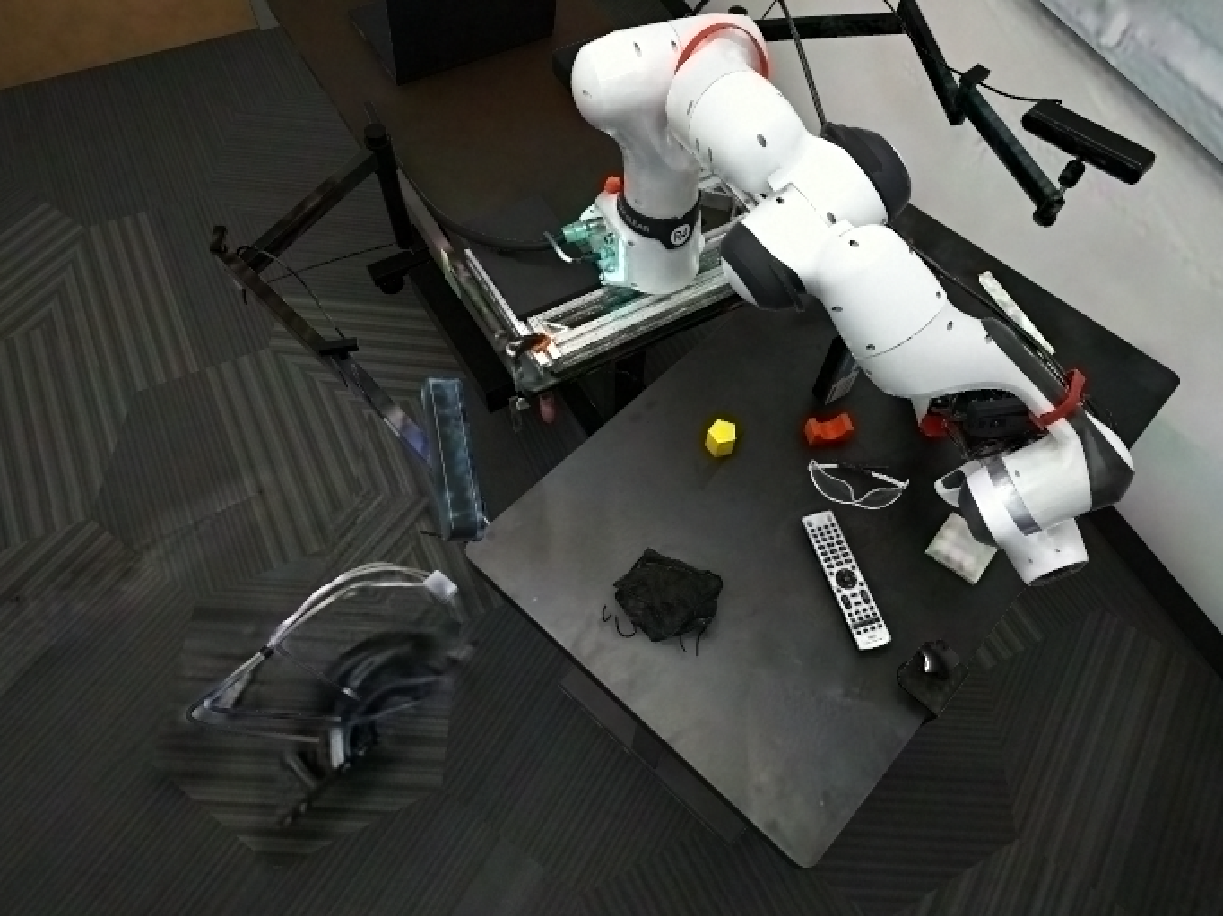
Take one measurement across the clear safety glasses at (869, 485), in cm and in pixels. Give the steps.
Actual span ≈ 12.5 cm
Opposite edges: (812, 478), (901, 490)
Apparent span = √((901 − 812)² + (490 − 478)²) = 90 px
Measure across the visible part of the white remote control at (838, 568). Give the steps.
Actual span ≈ 20.7 cm
Opposite edges: (814, 513), (876, 650)
Apparent span = √((876 − 814)² + (650 − 513)²) = 150 px
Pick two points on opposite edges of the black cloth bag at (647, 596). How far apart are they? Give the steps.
Actual span ≈ 13.7 cm
Opposite edges: (613, 583), (711, 621)
Apparent span = √((711 − 613)² + (621 − 583)²) = 105 px
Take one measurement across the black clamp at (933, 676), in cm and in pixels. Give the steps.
Actual span ≈ 7.6 cm
Opposite edges: (913, 697), (956, 654)
Apparent span = √((956 − 913)² + (697 − 654)²) = 61 px
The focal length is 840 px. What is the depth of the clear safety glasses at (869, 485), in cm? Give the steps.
Distance = focal length × actual span ÷ apparent span = 840 × 12.5 ÷ 90 = 116.7 cm
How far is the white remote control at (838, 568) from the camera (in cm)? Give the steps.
Distance = focal length × actual span ÷ apparent span = 840 × 20.7 ÷ 150 = 115.9 cm
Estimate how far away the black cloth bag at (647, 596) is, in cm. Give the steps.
Distance = focal length × actual span ÷ apparent span = 840 × 13.7 ÷ 105 = 109.6 cm
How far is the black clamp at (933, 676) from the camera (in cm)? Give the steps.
Distance = focal length × actual span ÷ apparent span = 840 × 7.6 ÷ 61 = 104.7 cm
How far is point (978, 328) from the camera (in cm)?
86.3
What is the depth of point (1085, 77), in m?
1.703
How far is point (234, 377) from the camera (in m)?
2.267
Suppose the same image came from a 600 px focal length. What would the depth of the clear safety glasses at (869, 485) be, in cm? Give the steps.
Distance = focal length × actual span ÷ apparent span = 600 × 12.5 ÷ 90 = 83.3 cm
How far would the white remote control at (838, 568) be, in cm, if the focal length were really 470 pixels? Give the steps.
Distance = focal length × actual span ÷ apparent span = 470 × 20.7 ÷ 150 = 64.9 cm
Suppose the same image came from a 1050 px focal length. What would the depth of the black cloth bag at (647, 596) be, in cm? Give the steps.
Distance = focal length × actual span ÷ apparent span = 1050 × 13.7 ÷ 105 = 137.0 cm
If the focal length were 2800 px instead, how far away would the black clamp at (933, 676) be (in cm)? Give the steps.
Distance = focal length × actual span ÷ apparent span = 2800 × 7.6 ÷ 61 = 348.9 cm
